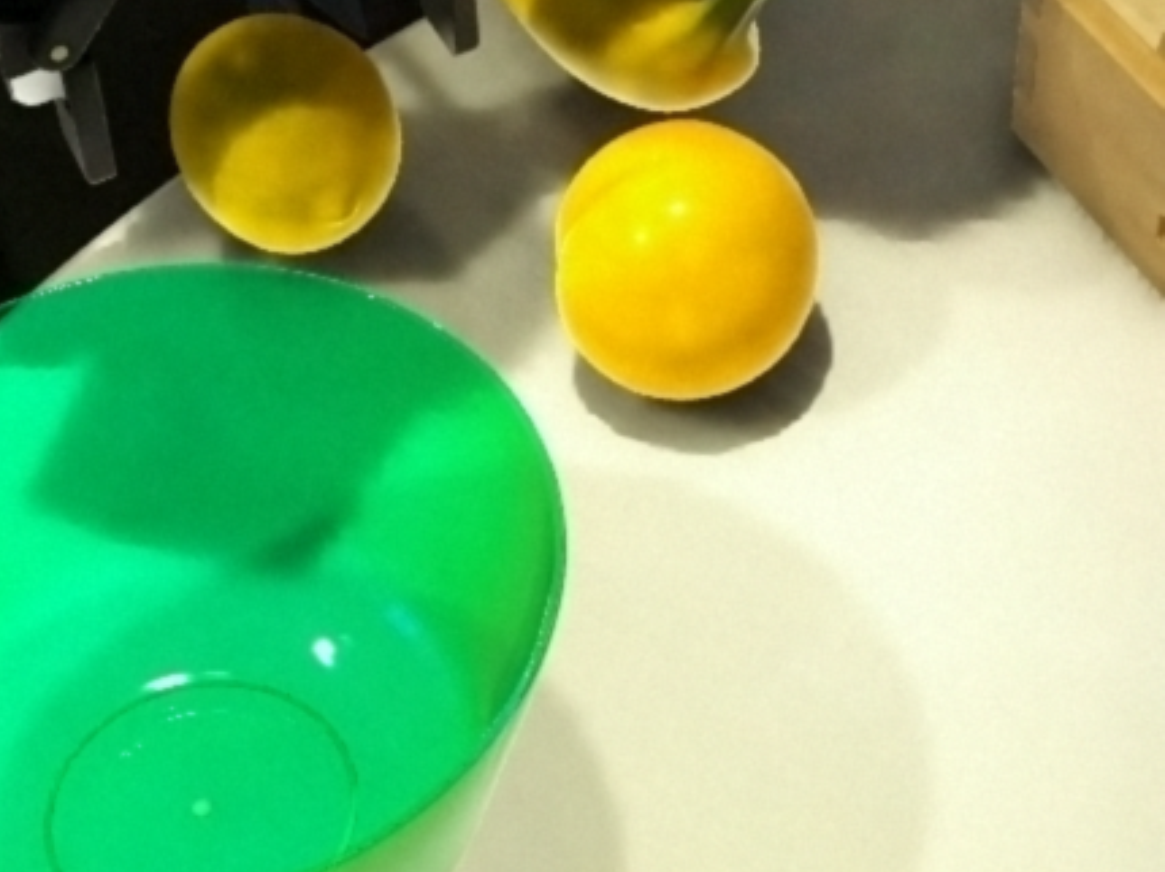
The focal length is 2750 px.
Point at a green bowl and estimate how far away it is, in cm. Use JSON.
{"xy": [326, 667], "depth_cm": 56.8}
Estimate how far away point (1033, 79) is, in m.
0.643
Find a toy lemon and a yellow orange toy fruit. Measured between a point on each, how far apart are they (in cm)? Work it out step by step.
Toy lemon: pixel (272, 155), depth ≈ 62.5 cm
Yellow orange toy fruit: pixel (735, 269), depth ≈ 58.2 cm
Difference across the image ≈ 10.2 cm
Depth difference = 62.5 − 58.2 = 4.3 cm
Total distance = √(difference across the image² + depth difference²) = √(10.2² + 4.3²) = 11.1 cm
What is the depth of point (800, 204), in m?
0.597
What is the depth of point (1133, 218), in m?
0.620
